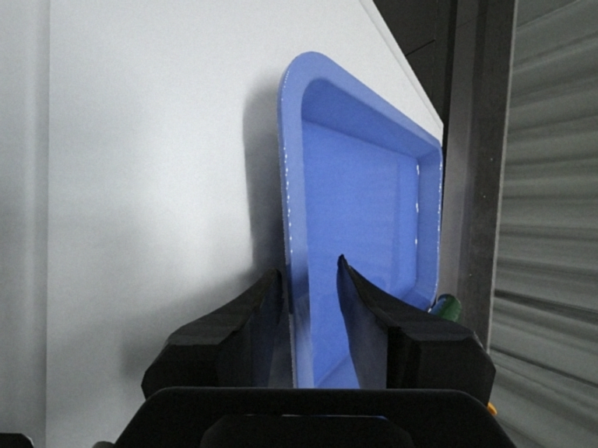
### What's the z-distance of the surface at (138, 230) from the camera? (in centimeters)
7.8 centimeters

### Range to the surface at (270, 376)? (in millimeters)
129 millimeters

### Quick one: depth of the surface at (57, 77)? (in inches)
2.4 inches

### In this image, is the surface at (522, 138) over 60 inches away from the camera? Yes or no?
no

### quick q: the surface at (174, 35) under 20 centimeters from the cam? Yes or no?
yes

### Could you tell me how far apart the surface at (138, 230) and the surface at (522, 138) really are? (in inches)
47.1 inches

